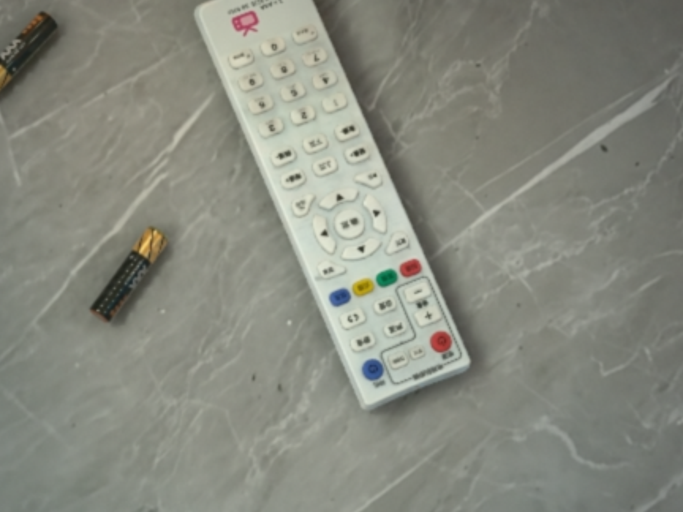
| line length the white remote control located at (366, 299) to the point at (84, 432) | 12.6 cm. |
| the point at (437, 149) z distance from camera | 103.1 cm. |
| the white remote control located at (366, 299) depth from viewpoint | 99.3 cm. |
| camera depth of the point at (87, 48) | 102.7 cm. |
